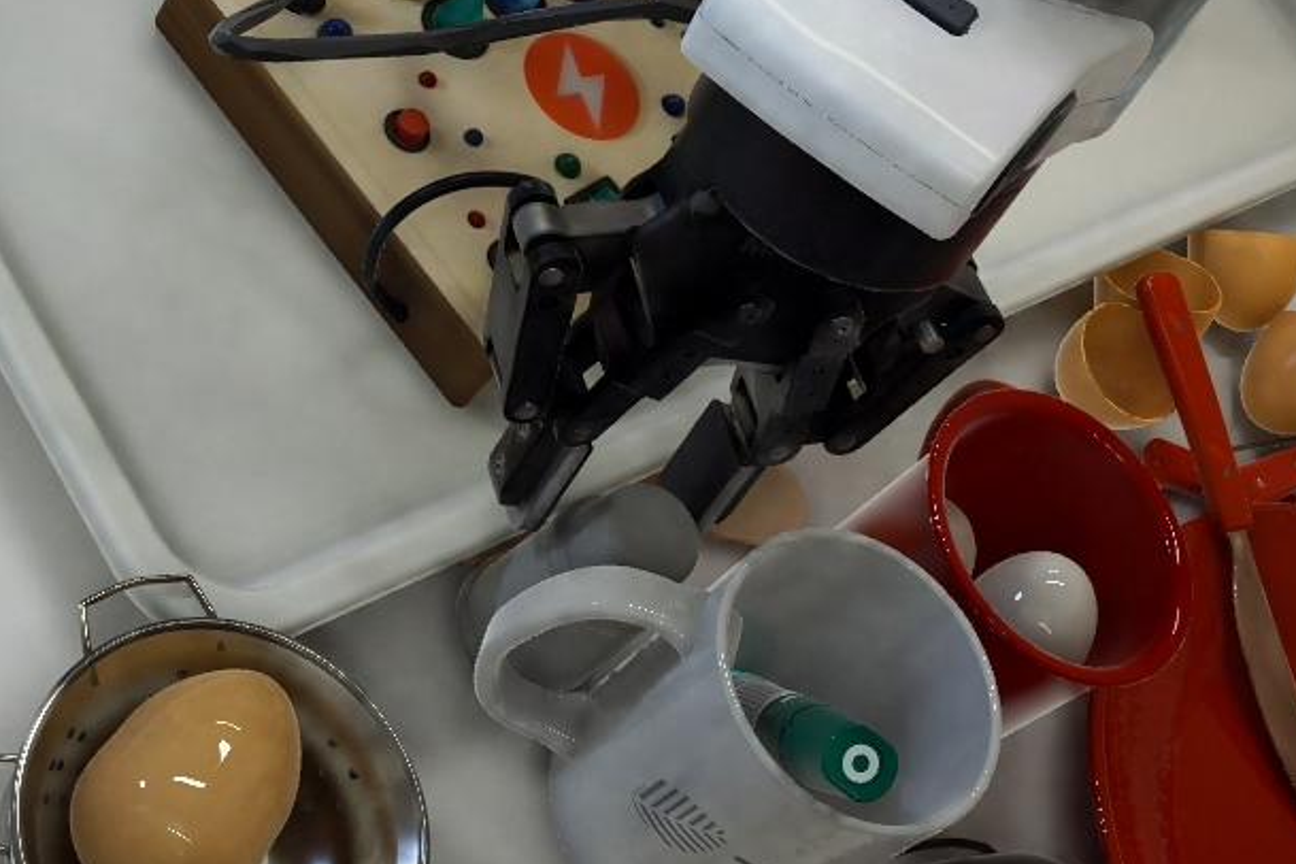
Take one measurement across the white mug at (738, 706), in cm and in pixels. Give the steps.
Actual size ≈ 11.9 cm
Edges: (553, 811), (945, 591)
Apparent size = √((945 - 553)² + (811 - 591)²) = 450 px
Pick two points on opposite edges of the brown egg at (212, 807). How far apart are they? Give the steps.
Actual size ≈ 4.4 cm
Edges: (122, 726), (265, 855)
Apparent size = √((265 - 122)² + (855 - 726)²) = 193 px
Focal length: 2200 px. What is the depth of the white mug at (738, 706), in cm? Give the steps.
Distance = focal length · actual size / apparent size = 2200 · 11.9 / 450 = 58.2 cm
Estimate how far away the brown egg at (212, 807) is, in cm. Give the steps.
Distance = focal length · actual size / apparent size = 2200 · 4.4 / 193 = 50.2 cm
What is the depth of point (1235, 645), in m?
0.744
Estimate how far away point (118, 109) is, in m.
0.635
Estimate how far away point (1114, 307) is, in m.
0.766
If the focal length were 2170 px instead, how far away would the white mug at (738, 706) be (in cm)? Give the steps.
Distance = focal length · actual size / apparent size = 2170 · 11.9 / 450 = 57.4 cm
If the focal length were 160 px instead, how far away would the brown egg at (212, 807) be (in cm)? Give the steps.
Distance = focal length · actual size / apparent size = 160 · 4.4 / 193 = 3.6 cm
